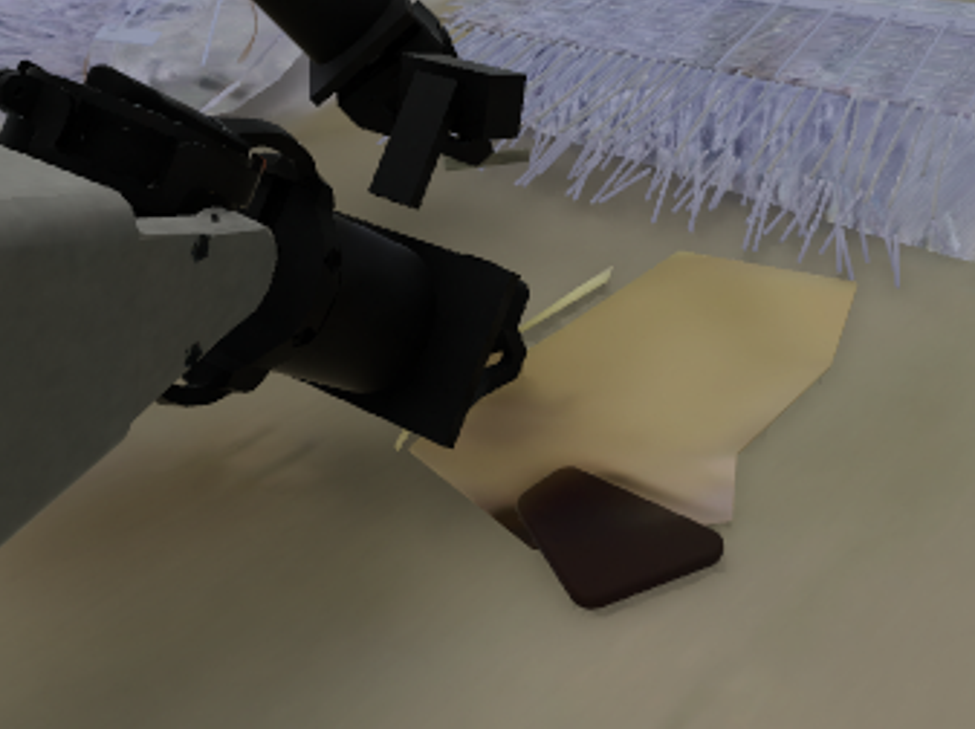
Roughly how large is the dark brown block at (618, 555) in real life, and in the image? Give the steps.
Physical size ≈ 6.3 cm
Opposite edges: (518, 509), (673, 580)
Size in pixels = √((673 - 518)² + (580 - 509)²) = 170 px
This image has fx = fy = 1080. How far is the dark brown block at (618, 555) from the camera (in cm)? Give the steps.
Distance from the camera = focal length × physical size / size in pixels = 1080 × 6.3 / 170 = 40.0 cm
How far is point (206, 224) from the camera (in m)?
0.264
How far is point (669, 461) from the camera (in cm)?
43.8
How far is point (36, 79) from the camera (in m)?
0.262
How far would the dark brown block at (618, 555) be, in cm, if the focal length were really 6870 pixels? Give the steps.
Distance from the camera = focal length × physical size / size in pixels = 6870 × 6.3 / 170 = 254.6 cm
